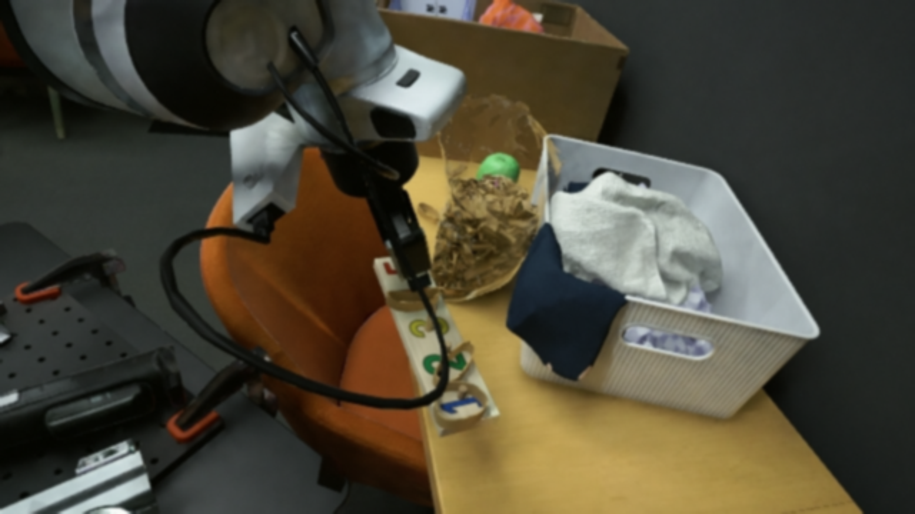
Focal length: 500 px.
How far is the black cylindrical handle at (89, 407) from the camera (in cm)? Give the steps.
Physical size ≈ 5.4 cm
Opposite edges: (79, 371), (96, 429)
Apparent size = sqrt((96 - 79)^2 + (429 - 371)^2) = 60 px
Depth = focal length * physical size / apparent size = 500 * 5.4 / 60 = 45.0 cm
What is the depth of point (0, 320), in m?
0.533
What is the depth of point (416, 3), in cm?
110.8
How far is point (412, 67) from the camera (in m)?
0.350
